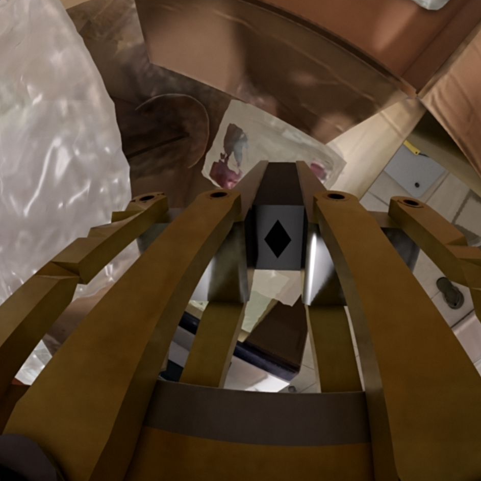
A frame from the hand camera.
depth from camera for the point at (158,97)
191 mm
I need the approach-axis distance from the fingertips to the point at (412,16).
78 mm
Can you see if the point at (202,128) is left of the fingertips? (Y/N)
Y
how far forward must the claw go to be level with the point at (202,128)
105 mm
left or right to line up w/ the point at (158,97)?
Left
